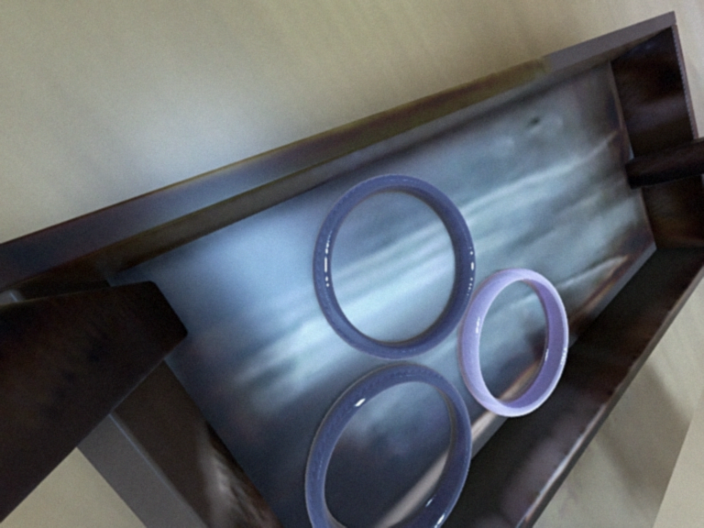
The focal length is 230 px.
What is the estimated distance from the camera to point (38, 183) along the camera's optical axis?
0.062 meters

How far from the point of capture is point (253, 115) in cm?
8.1

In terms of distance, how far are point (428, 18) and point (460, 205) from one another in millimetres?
89

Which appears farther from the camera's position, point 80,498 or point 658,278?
point 658,278

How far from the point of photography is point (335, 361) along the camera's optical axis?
84mm

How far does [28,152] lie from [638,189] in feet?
1.004

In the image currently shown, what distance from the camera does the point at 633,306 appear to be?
0.140 metres

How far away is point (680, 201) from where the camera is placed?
0.155m

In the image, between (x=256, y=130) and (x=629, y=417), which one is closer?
(x=256, y=130)

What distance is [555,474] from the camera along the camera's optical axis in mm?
90

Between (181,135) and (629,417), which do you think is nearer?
(181,135)

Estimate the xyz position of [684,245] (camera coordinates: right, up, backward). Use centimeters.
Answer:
(23.1, 1.3, -16.3)

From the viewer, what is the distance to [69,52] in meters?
0.064

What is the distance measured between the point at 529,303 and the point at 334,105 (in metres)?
0.133

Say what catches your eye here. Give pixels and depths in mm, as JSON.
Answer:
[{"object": "dark slate-blue bangle", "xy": [369, 185], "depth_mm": 79}, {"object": "lavender bangle bracelet", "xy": [512, 407], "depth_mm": 106}]

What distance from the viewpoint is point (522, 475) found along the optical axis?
94mm

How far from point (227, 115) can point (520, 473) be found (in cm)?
17.5

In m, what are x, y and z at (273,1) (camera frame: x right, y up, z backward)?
(-0.028, 0.094, -0.084)
